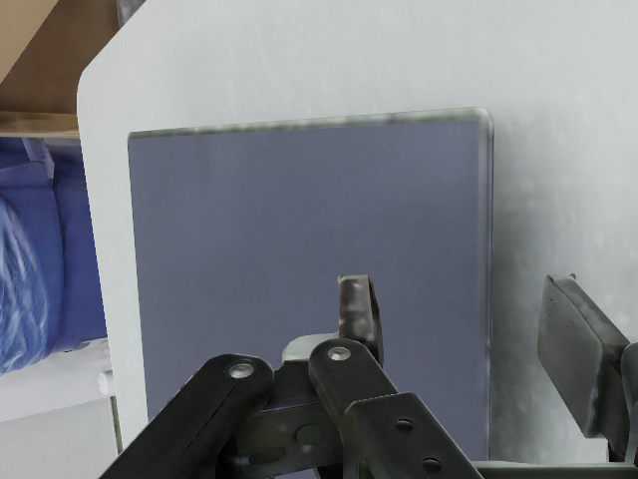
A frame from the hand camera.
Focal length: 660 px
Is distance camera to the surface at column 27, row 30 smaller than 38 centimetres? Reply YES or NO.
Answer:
NO
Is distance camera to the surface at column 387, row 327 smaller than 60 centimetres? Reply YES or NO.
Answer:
YES
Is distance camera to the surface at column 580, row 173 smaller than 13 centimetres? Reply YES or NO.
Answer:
NO
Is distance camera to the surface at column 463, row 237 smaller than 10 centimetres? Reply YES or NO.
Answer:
NO
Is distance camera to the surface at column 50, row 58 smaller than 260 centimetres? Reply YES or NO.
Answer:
YES
